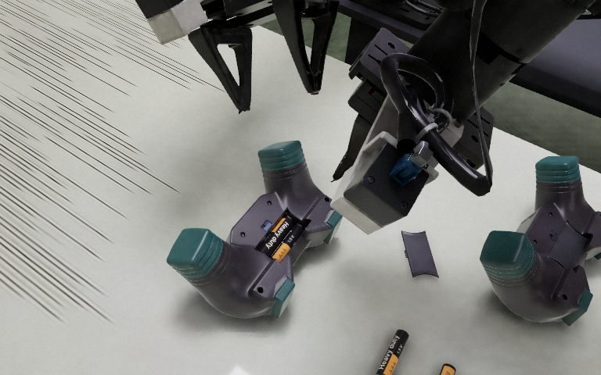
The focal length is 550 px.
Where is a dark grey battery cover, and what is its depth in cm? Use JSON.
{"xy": [574, 241], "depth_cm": 46.1}
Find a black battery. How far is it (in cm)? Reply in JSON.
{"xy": [398, 337], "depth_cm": 41.0}
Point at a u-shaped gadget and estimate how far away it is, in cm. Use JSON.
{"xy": [246, 268], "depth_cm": 40.8}
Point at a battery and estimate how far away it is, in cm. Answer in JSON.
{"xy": [271, 242], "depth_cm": 43.6}
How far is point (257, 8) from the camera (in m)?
0.436
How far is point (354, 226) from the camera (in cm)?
49.8
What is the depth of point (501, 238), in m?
0.416
